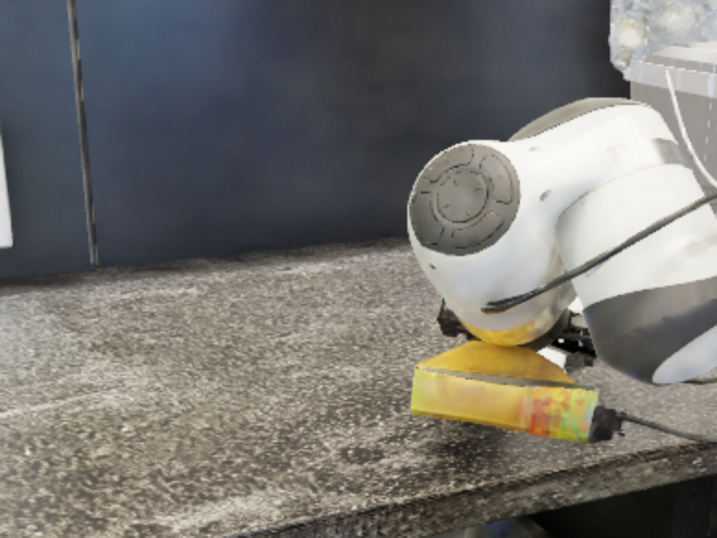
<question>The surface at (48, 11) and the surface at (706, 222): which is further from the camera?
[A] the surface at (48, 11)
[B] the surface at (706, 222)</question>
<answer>[A]</answer>
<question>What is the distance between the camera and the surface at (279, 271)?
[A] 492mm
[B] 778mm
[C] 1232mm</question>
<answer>[C]</answer>
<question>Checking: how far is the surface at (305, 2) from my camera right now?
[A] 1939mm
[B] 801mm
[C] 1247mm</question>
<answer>[C]</answer>
